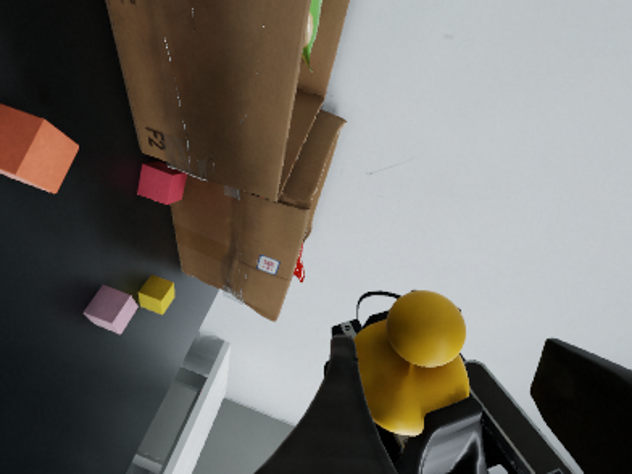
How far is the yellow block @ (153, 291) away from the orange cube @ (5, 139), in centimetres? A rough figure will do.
About 32 centimetres.
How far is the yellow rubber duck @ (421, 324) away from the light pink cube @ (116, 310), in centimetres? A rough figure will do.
About 34 centimetres.
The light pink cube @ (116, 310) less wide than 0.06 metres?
Yes
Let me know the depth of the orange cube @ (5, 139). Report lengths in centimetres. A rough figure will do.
The depth is 20 centimetres.
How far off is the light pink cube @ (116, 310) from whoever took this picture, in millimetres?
The camera is 375 millimetres from the light pink cube @ (116, 310).
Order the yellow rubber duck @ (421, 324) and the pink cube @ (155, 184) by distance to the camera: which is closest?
The yellow rubber duck is closest.
